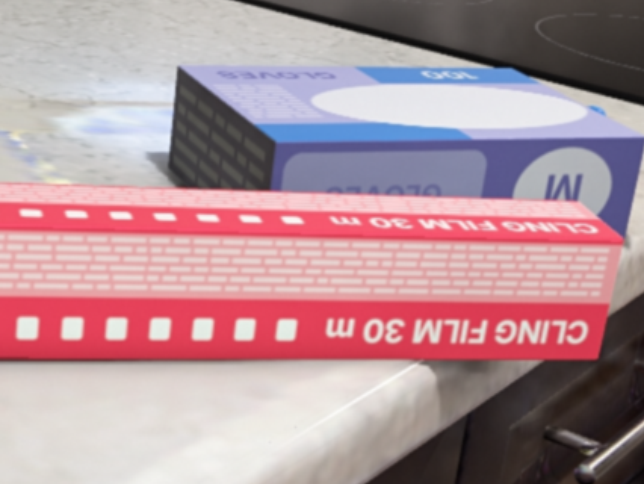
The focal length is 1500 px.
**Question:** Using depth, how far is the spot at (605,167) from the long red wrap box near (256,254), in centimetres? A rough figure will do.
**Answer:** Straight line: 24 centimetres.

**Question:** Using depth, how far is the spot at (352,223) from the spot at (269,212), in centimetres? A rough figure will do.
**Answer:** Straight line: 3 centimetres.

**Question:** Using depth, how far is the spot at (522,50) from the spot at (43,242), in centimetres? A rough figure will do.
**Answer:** Straight line: 67 centimetres.

